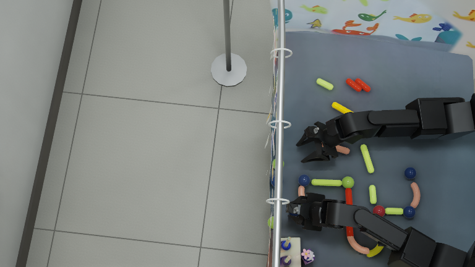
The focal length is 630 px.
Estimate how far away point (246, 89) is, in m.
2.74
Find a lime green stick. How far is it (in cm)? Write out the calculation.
Position in the image: (368, 165)
Opposite edges: (362, 144), (371, 172)
Apparent size = √((371 − 362)² + (172 − 144)²) = 29 px
True size ≈ 8.9 cm
Depth = focal length × true size / apparent size = 630 × 8.9 / 29 = 193.3 cm
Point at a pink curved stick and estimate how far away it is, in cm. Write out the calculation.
Position in the image: (415, 193)
Opposite edges: (415, 182), (415, 207)
Apparent size = 207 − 182 = 25 px
True size ≈ 7.2 cm
Depth = focal length × true size / apparent size = 630 × 7.2 / 25 = 181.4 cm
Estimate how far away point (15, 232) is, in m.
2.40
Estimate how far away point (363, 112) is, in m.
1.74
